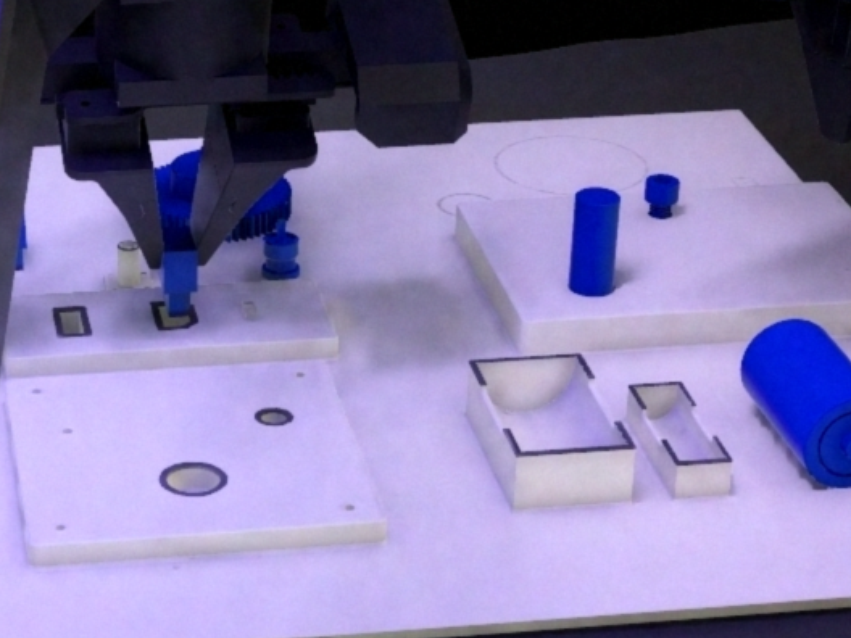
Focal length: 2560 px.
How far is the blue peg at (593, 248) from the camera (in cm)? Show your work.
Actual span ≈ 3.9 cm
Edge pixels: (590, 296), (598, 186)
Apparent span = √((598 − 590)² + (296 − 186)²) = 110 px
Distance from the camera = focal length × actual span ÷ apparent span = 2560 × 3.9 ÷ 110 = 90.8 cm
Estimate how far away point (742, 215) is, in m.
0.98
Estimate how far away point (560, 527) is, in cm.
80.2
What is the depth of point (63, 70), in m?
0.84
